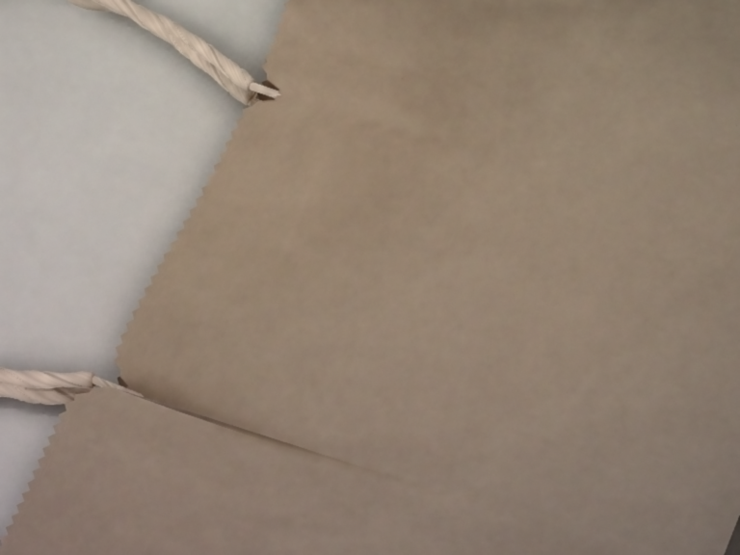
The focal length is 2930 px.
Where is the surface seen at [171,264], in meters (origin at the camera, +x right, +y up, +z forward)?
(-0.044, 0.003, 0.650)

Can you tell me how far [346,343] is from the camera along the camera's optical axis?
0.626 m

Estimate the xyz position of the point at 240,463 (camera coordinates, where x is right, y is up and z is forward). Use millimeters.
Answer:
(-27, -39, 621)

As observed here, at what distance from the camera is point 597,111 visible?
627mm

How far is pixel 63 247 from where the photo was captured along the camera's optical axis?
66.6 centimetres

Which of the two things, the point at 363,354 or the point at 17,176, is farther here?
the point at 17,176

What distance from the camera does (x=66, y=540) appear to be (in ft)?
2.041

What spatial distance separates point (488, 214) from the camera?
626 mm

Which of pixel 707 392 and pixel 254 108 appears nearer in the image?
pixel 707 392

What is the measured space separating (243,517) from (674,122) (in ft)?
0.405

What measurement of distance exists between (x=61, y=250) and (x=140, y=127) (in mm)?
34

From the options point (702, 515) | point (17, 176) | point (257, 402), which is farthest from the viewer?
point (17, 176)

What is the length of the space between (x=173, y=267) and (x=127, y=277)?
1.9cm

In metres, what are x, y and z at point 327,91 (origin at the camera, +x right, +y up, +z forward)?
(-0.010, 0.042, 0.653)

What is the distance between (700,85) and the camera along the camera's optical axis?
62.1 centimetres

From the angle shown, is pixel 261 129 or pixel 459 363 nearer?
pixel 459 363

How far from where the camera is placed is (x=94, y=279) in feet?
2.179

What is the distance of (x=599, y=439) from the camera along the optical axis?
600 mm

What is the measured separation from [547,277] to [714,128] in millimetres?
47

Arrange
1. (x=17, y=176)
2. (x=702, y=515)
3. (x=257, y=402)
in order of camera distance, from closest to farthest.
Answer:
(x=702, y=515)
(x=257, y=402)
(x=17, y=176)

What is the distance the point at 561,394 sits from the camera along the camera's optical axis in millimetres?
606

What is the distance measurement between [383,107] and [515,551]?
109 millimetres

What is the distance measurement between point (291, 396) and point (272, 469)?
17 millimetres
